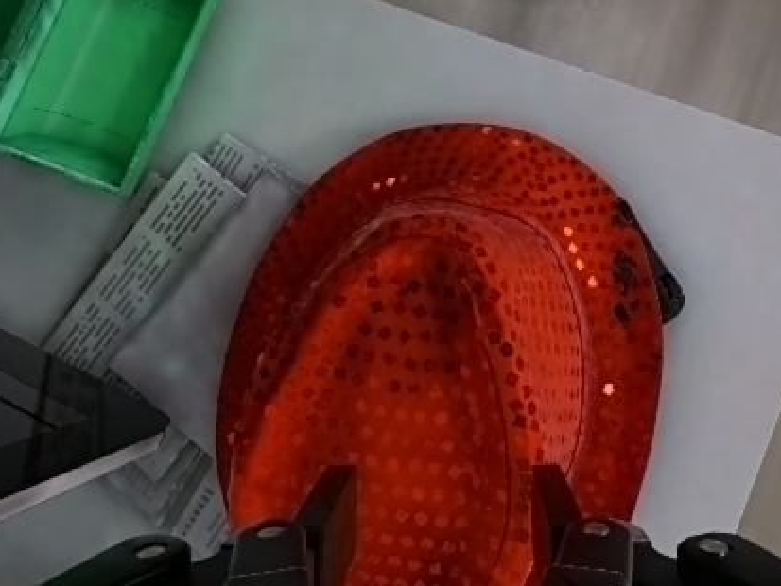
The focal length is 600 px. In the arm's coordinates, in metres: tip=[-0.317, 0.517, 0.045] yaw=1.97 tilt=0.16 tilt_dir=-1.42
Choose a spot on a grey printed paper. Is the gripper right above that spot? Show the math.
Grey printed paper: pixel (140, 494)
Going straight down, the gripper lands at: (479, 438)
Gap right in the picture ≈ -0.203 m
Gap up in the picture ≈ -0.063 m
Picture right, in the arm's axes = (cos(yaw), sin(yaw)) = (cos(1.97), sin(1.97)) = (-0.389, 0.921)
Picture up, in the arm's axes = (-sin(yaw), cos(yaw)) = (-0.921, -0.389)
Move = gap right · picture right + gap up · picture up = -0.203 · (-0.389, 0.921) + (-0.063) · (-0.921, -0.389) = (0.137, -0.162) m
New position = tip + move = (-0.317, 0.517) + (0.137, -0.162) = (-0.180, 0.355) m
Length of the move = √(0.137² + (-0.162)²) = 0.212 m
Lined up (within 0.02 m)? 0.212 ≥ 0.02, so no
